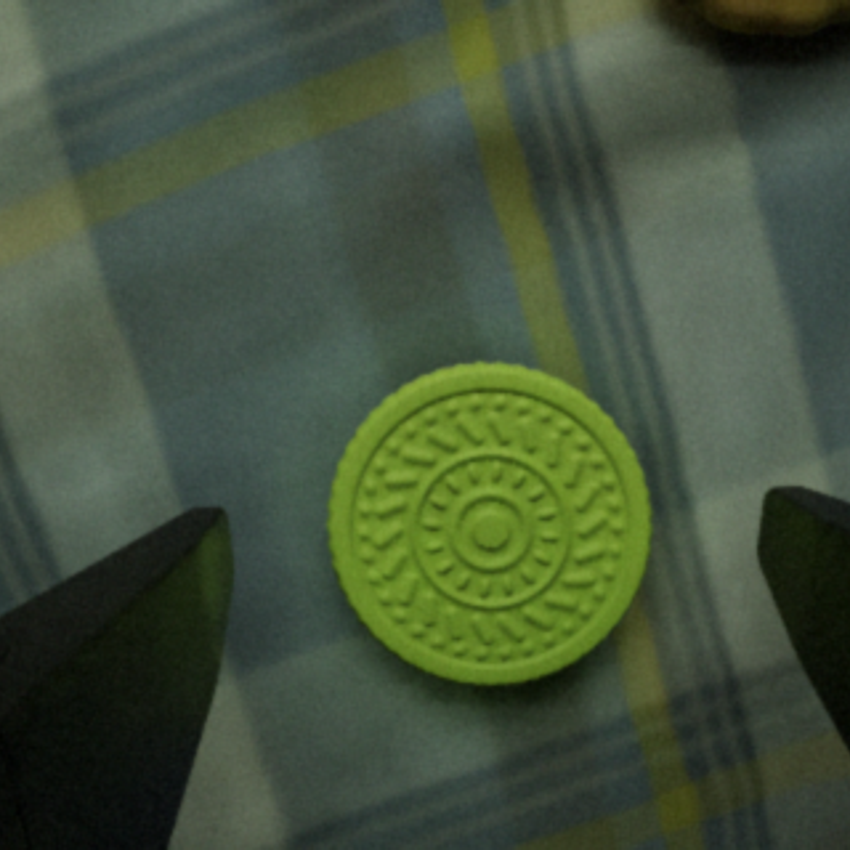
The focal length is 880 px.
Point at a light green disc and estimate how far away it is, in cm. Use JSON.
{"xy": [513, 577], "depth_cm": 11.9}
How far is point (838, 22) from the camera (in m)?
0.11
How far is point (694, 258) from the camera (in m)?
0.12
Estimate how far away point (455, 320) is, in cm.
12.2
